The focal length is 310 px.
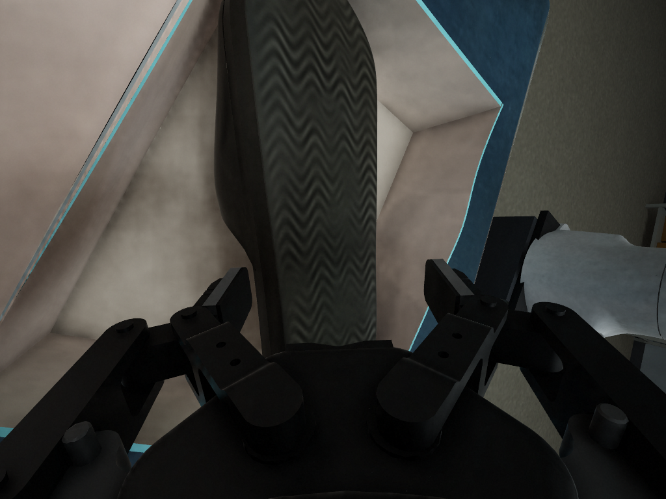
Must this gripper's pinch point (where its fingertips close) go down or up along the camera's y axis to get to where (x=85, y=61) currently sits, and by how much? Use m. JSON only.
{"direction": "up", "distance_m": 0.076}

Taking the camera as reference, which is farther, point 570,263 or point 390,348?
point 570,263

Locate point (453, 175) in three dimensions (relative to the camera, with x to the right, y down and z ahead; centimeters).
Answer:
(9.8, -6.0, 24.8)

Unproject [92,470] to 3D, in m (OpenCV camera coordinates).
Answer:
(-0.050, 0.046, 0.063)

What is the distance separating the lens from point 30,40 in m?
0.087

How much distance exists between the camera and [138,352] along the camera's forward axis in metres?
0.093

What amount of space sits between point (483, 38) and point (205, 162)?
0.372 m

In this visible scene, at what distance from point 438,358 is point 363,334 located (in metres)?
0.144

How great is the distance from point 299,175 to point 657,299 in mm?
431

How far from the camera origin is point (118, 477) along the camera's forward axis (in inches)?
2.43

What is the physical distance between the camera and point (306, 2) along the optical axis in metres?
0.170

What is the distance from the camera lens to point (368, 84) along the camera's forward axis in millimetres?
204

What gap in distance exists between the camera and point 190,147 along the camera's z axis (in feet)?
0.715

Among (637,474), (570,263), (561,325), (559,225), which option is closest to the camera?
(637,474)

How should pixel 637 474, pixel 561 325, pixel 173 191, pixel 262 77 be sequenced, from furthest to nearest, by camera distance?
pixel 173 191
pixel 262 77
pixel 561 325
pixel 637 474

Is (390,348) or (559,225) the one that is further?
(559,225)

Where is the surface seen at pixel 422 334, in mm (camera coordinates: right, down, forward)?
(105, 100, 359)

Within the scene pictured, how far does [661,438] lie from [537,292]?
1.471ft

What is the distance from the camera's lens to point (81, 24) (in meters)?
0.097

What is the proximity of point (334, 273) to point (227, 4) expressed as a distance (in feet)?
0.495

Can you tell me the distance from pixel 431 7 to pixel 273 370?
0.404m

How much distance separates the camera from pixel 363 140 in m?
0.203

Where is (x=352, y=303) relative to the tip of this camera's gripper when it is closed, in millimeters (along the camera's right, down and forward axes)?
(11, 22, 47)

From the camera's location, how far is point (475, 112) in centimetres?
25.8

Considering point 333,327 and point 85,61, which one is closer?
point 85,61

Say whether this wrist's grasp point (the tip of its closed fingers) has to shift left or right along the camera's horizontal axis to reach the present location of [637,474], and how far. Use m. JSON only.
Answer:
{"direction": "right", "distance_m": 0.056}

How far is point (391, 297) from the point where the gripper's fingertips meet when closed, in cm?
10.5
